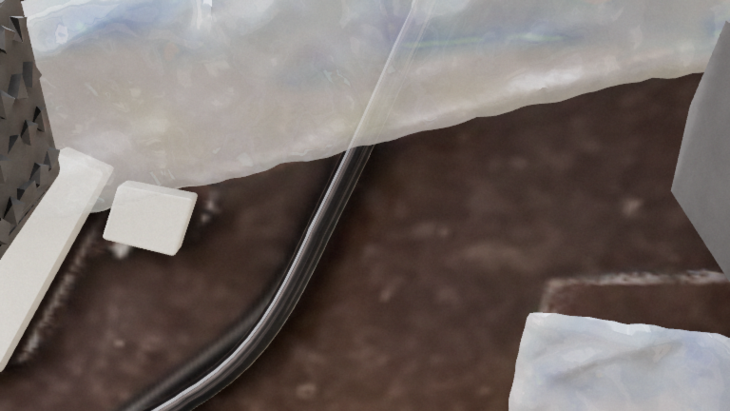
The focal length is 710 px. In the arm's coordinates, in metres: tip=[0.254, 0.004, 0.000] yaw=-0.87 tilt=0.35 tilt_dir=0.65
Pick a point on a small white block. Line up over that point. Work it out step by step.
Small white block: pixel (165, 217)
Going straight down, the gripper lands at: (361, 69)
Offset right in the image ~ -0.046 m
Offset up in the image ~ -0.038 m
Image right, in the arm's axes = (cos(yaw), sin(yaw)) = (cos(-0.87), sin(-0.87)) = (0.645, -0.764)
Image up, in the arm's axes = (-sin(yaw), cos(yaw)) = (0.764, 0.645)
Move = offset right * image right + offset up * image up = -0.046 * (0.645, -0.764) + (-0.038) * (0.764, 0.645) = (-0.059, 0.011) m
Goal = tip + move = (0.254, 0.004) + (-0.059, 0.011) = (0.195, 0.015) m
Distance to move = sqrt((-0.059)**2 + 0.011**2) = 0.060 m
Lined up already (within 0.02 m)? 0.060 >= 0.02, so no
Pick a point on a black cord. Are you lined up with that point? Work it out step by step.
Black cord: pixel (233, 364)
Going straight down, the gripper lands at: (361, 69)
Offset right in the image ~ -0.030 m
Offset up in the image ~ -0.077 m
Image right, in the arm's axes = (cos(yaw), sin(yaw)) = (cos(-0.87), sin(-0.87)) = (0.645, -0.764)
Image up, in the arm's axes = (-sin(yaw), cos(yaw)) = (0.764, 0.645)
Move = offset right * image right + offset up * image up = -0.030 * (0.645, -0.764) + (-0.077) * (0.764, 0.645) = (-0.078, -0.027) m
Goal = tip + move = (0.254, 0.004) + (-0.078, -0.027) = (0.176, -0.023) m
Distance to move = sqrt((-0.078)**2 + (-0.027)**2) = 0.083 m
Lined up (within 0.02 m)? 0.083 >= 0.02, so no
